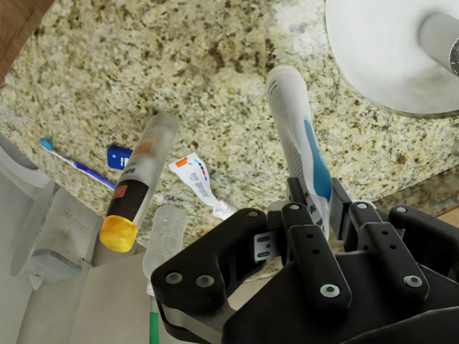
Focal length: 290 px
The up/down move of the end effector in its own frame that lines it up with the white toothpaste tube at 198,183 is 3.9 inches down.
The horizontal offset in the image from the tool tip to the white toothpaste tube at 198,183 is 4.9 inches left.
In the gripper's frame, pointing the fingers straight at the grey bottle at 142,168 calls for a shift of 5.9 inches left and 0.9 inches down.
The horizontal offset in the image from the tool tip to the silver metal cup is 9.7 inches right.
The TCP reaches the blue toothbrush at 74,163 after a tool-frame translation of 13.3 inches left, 2.4 inches down and 9.1 inches forward.
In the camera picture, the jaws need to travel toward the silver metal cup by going up.
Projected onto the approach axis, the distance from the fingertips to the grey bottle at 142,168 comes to 4.1 inches.
